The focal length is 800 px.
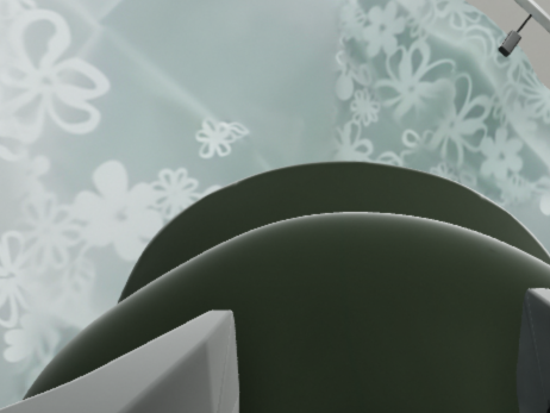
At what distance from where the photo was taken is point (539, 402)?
0.084 m

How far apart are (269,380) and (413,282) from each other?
1.17 inches

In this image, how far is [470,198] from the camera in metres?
0.289

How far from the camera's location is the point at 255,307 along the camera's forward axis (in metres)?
0.132

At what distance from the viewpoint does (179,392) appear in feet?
0.229

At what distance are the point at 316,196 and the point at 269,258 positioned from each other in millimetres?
140

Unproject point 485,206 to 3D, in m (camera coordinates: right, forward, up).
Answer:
(0.077, 0.287, 0.000)

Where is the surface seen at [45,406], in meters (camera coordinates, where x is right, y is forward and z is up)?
(-0.016, 0.058, -0.014)

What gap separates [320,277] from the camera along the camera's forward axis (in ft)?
0.445

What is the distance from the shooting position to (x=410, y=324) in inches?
4.96

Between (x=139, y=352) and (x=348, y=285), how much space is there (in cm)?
6.4

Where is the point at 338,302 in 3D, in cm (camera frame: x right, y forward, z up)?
(1.1, 13.1, -1.6)

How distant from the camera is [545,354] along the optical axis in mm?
81

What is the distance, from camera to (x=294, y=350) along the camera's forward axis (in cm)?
12.5

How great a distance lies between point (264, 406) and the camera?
11.8cm

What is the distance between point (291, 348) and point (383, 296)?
0.058 feet
